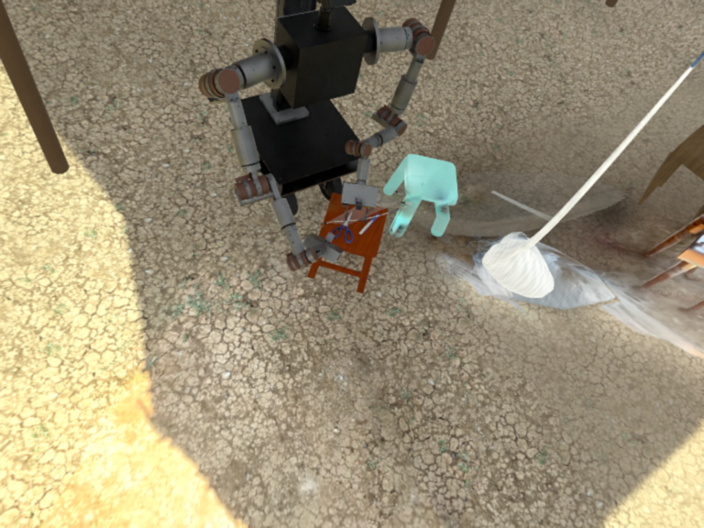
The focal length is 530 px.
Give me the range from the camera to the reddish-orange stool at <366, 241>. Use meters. 2.23
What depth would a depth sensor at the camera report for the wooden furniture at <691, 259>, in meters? 2.47
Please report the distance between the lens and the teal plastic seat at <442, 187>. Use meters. 2.47
